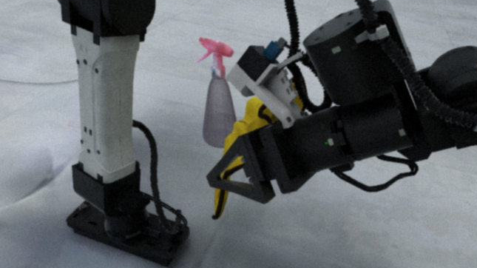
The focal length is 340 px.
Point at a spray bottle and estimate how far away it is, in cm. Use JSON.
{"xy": [221, 118], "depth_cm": 77.1}
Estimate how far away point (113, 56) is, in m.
0.388
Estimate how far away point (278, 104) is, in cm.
34.2
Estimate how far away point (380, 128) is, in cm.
28.9
